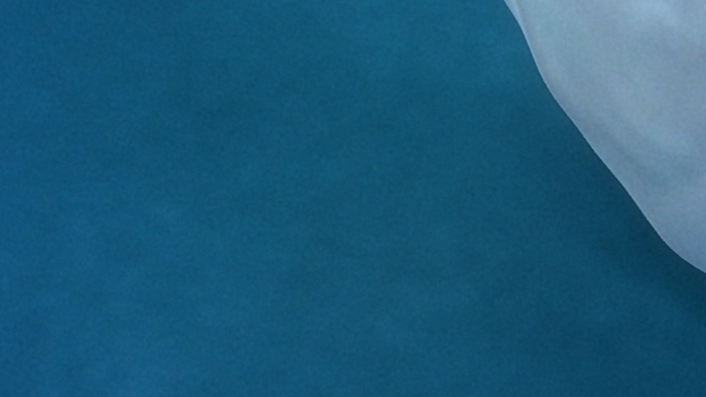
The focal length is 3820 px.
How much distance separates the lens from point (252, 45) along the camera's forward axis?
2.032 feet

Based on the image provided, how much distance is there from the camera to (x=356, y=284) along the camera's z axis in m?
0.58

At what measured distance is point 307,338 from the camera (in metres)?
0.57

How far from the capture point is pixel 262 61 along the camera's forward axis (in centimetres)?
61.6

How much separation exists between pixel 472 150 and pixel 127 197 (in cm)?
5.4

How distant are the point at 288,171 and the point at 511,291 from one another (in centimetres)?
4.5

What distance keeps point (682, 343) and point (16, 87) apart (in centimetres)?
12.2

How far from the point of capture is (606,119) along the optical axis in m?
0.54

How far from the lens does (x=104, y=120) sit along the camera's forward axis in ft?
2.00

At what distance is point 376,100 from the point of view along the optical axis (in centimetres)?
60.7

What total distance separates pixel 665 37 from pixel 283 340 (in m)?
0.08

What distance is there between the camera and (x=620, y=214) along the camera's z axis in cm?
58.4

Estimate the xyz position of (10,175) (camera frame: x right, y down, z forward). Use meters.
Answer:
(-0.054, -0.004, 0.601)

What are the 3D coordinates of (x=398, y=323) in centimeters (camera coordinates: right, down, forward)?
(0.7, 1.9, 57.0)

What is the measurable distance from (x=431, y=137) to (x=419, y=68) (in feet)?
0.06

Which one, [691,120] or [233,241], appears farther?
[233,241]

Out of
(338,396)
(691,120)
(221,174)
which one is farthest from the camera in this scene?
(221,174)

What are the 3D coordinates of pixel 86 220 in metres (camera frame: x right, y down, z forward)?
(-0.041, 0.003, 0.592)

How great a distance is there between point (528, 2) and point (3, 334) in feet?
0.32

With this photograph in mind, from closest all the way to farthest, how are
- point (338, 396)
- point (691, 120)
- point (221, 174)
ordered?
point (691, 120), point (338, 396), point (221, 174)

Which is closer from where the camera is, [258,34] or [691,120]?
[691,120]

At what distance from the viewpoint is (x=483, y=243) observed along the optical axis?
0.58 meters

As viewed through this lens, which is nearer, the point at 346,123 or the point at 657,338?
the point at 657,338
